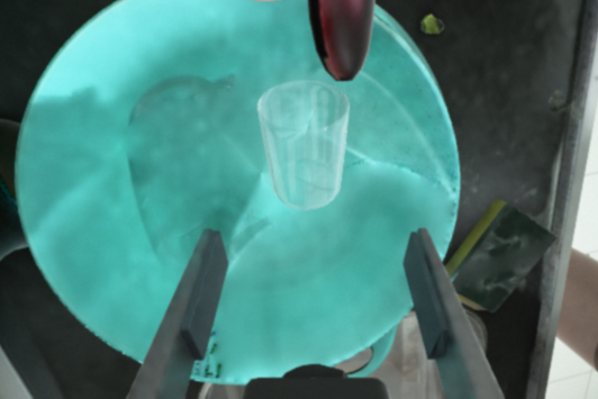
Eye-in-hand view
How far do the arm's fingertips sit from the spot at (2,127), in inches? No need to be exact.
about 9 in
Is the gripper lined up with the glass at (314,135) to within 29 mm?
yep
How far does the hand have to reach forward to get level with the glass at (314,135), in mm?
about 66 mm
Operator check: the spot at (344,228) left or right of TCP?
right
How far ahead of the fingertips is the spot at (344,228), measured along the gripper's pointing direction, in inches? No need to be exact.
about 4 in
